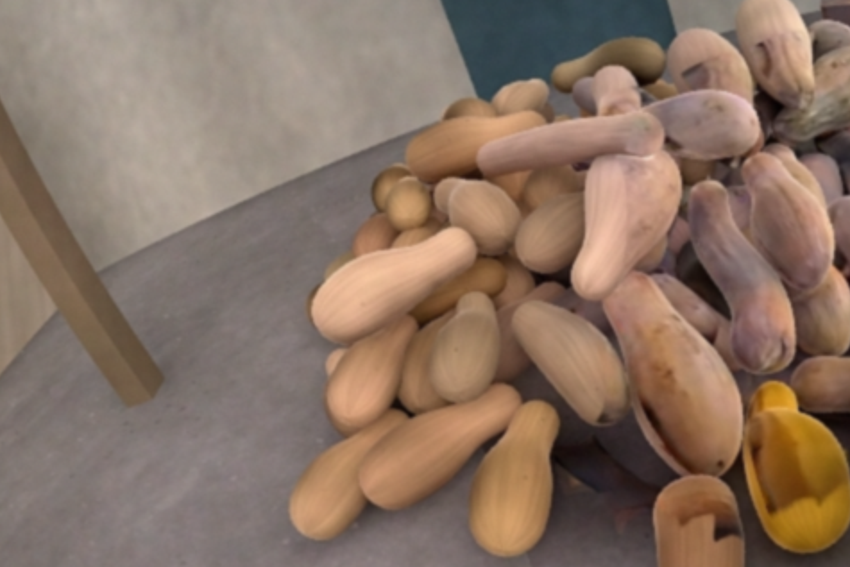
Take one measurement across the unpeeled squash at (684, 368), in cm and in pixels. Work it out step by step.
Physical span ~ 12.7 cm
Endpoints: (631, 395), (717, 352)
Apparent span = sqrt((717 - 631)**2 + (395 - 352)**2) = 96 px
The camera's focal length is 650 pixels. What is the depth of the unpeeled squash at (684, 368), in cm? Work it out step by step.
Distance from the camera = focal length * physical span / apparent span = 650 * 12.7 / 96 = 86.0 cm
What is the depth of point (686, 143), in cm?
93.8
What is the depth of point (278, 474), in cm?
113.2
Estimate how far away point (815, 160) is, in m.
1.147
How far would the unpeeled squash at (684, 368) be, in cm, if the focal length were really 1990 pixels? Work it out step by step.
Distance from the camera = focal length * physical span / apparent span = 1990 * 12.7 / 96 = 263.3 cm
